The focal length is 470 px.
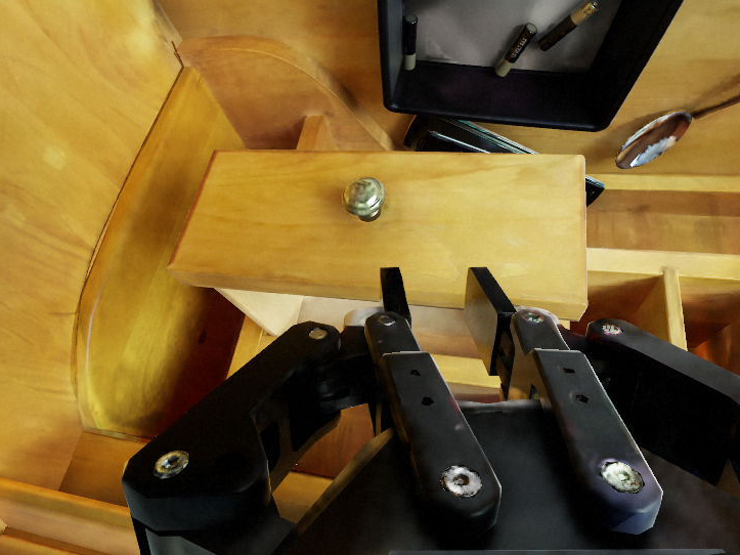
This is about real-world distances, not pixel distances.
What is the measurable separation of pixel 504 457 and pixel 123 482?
6.4 centimetres

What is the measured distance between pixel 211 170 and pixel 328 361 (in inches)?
7.65

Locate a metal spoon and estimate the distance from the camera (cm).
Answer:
(666, 124), 39.3 cm

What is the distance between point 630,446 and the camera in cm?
7.8

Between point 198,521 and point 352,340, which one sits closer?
point 198,521

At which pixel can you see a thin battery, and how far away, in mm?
(407,57), 363 mm

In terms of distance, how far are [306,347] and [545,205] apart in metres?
0.154

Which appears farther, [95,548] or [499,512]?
[95,548]

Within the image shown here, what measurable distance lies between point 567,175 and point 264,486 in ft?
0.666

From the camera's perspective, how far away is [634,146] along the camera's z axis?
1.339 ft

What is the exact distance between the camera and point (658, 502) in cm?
6.9

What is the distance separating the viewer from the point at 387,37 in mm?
309

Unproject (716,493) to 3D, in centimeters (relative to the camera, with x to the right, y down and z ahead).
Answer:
(5.8, 3.6, 7.9)

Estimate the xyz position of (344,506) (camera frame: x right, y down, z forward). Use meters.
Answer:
(-0.004, 0.036, 0.075)

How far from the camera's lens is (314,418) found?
123 millimetres

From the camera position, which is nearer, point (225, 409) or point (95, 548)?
point (225, 409)

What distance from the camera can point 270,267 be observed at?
0.235 meters

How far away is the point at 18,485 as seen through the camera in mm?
266

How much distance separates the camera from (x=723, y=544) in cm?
6.9
